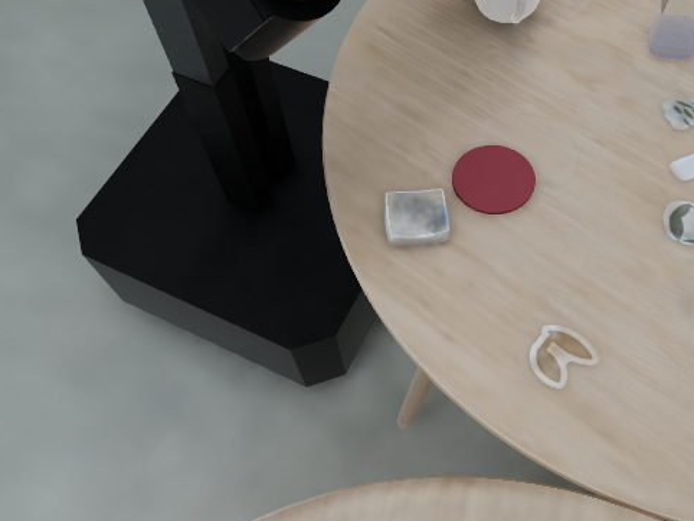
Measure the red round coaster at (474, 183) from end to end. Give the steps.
True size: about 9.0 cm
Edges: (452, 179), (535, 179)
Apparent size = 535 - 452 = 83 px
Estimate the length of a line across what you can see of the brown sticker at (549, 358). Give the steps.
True size: about 6.1 cm
Edges: (532, 371), (582, 336)
Apparent size = sqrt((582 - 532)^2 + (371 - 336)^2) = 61 px
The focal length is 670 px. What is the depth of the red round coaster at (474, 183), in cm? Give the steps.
Depth = focal length * true size / apparent size = 670 * 9.0 / 83 = 72.7 cm
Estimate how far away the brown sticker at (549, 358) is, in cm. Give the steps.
Depth = focal length * true size / apparent size = 670 * 6.1 / 61 = 67.0 cm
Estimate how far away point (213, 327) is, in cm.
135.0
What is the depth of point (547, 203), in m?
0.716
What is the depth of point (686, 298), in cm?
66.3
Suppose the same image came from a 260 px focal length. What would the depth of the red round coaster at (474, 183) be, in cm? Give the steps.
Depth = focal length * true size / apparent size = 260 * 9.0 / 83 = 28.2 cm
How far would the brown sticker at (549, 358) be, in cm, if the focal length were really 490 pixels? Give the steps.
Depth = focal length * true size / apparent size = 490 * 6.1 / 61 = 49.0 cm
